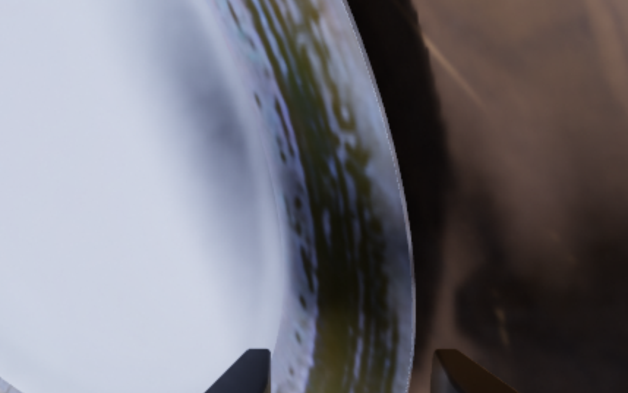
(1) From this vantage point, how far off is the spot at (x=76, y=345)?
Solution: Approximately 0.25 m.
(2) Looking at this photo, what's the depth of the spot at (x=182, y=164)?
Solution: Close to 0.18 m.
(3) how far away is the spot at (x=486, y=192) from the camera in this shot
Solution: Close to 0.14 m.
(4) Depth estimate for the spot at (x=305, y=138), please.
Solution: Depth: 0.14 m.
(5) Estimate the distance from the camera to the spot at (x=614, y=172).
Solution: Close to 0.13 m.
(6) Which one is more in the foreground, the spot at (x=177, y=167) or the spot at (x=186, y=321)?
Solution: The spot at (x=177, y=167) is in front.
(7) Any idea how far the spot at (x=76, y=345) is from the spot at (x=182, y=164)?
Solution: Looks like 0.09 m.
